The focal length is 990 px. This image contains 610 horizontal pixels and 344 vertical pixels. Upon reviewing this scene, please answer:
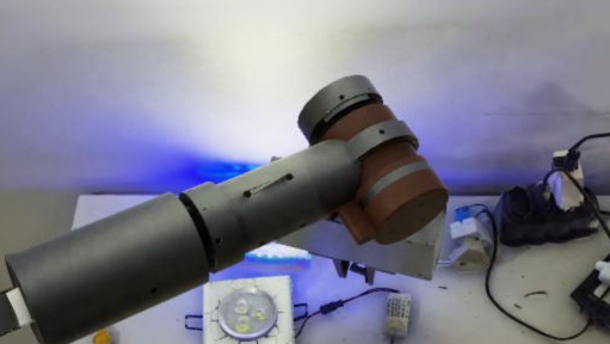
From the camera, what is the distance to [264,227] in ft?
1.894

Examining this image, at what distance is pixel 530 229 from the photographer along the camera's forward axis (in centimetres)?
94.5

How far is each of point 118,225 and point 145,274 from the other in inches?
1.24

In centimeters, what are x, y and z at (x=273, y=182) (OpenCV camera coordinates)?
(-1.8, 0.6, 58.3)

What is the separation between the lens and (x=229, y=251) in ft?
1.861

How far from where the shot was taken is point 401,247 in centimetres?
76.9

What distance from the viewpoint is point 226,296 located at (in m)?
0.921

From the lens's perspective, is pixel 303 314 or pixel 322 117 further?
pixel 303 314

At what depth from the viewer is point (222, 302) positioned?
0.918 metres

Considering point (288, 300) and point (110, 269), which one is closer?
point (110, 269)

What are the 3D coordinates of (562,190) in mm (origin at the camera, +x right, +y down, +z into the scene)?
(240, 17, 913)

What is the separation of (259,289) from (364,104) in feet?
1.144

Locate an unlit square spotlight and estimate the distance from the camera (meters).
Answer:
(229, 309), 0.915 meters

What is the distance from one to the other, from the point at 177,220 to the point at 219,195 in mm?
31

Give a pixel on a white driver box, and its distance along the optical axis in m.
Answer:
[398,327], 0.898 m

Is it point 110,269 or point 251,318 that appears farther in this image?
point 251,318

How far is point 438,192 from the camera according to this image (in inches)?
23.44

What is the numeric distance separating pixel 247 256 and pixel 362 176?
0.380 m

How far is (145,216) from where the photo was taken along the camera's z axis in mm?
553
